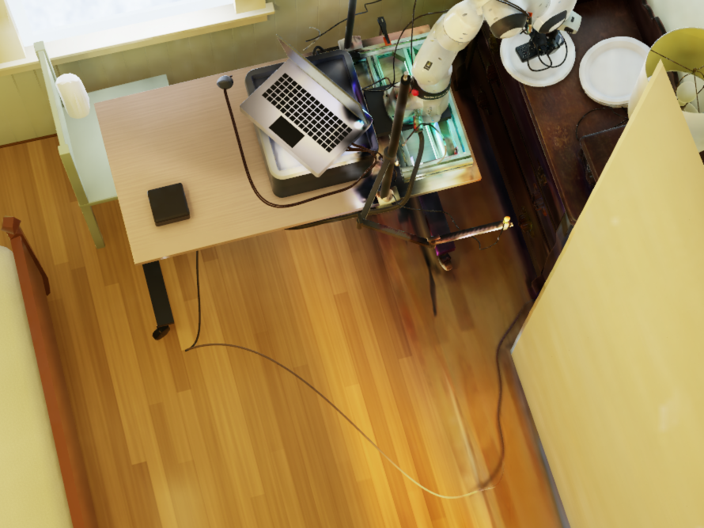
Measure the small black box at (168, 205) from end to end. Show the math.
Real span ≈ 12.3 cm
Endpoints: (164, 186), (173, 223)
Span in pixels = √((173 - 164)² + (223 - 186)²) = 38 px
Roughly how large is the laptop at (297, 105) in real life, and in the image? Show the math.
Real span ≈ 35.6 cm
Endpoints: (267, 79), (347, 148)
Span in pixels = √((347 - 267)² + (148 - 79)²) = 106 px
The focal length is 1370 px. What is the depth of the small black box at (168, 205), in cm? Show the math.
Distance from the camera = focal length × real span / span in pixels = 1370 × 12.3 / 38 = 443.4 cm
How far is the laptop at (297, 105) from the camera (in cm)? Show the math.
Distance from the camera = focal length × real span / span in pixels = 1370 × 35.6 / 106 = 460.1 cm
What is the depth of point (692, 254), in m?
3.169
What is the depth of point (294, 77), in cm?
446.2
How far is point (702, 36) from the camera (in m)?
4.022
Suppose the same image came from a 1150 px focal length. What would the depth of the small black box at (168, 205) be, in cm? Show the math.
Distance from the camera = focal length × real span / span in pixels = 1150 × 12.3 / 38 = 372.2 cm
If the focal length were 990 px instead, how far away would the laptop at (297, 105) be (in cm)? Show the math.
Distance from the camera = focal length × real span / span in pixels = 990 × 35.6 / 106 = 332.5 cm
